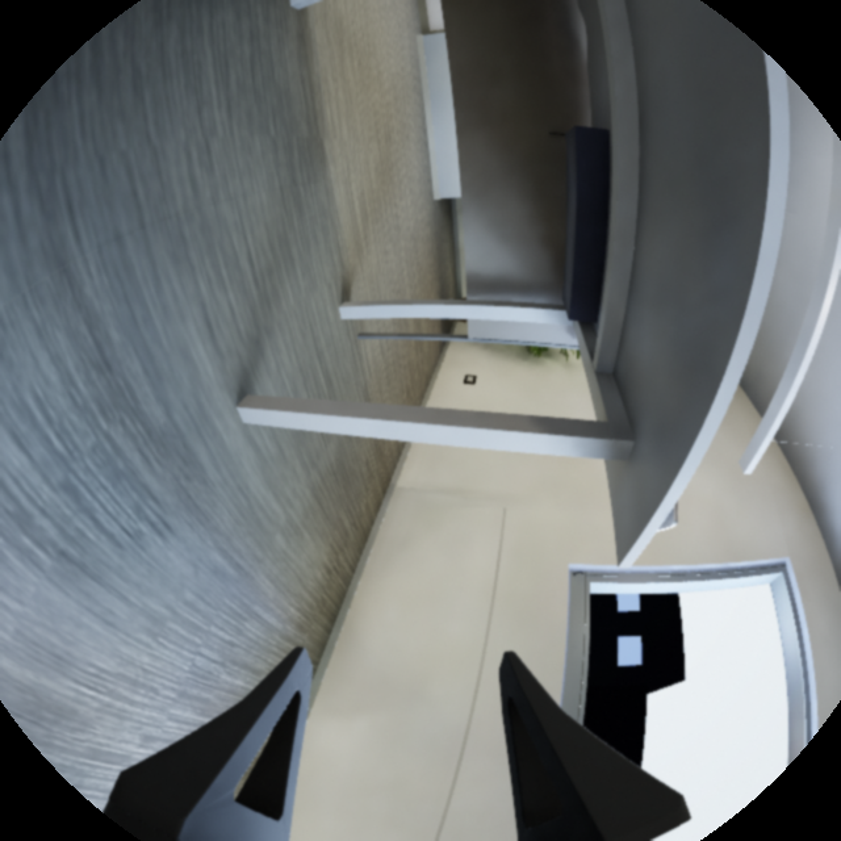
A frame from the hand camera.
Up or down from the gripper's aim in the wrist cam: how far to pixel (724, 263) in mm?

up 189

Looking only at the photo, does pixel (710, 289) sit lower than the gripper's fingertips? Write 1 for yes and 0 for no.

0

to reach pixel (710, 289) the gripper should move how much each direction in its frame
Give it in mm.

right 328, then up 161, then forward 238

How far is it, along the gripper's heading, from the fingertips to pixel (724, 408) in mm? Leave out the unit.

203

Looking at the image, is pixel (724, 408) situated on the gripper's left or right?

right

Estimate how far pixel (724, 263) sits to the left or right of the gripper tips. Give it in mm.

right 319

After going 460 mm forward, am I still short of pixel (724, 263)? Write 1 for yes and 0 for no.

0

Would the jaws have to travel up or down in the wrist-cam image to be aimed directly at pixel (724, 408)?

up

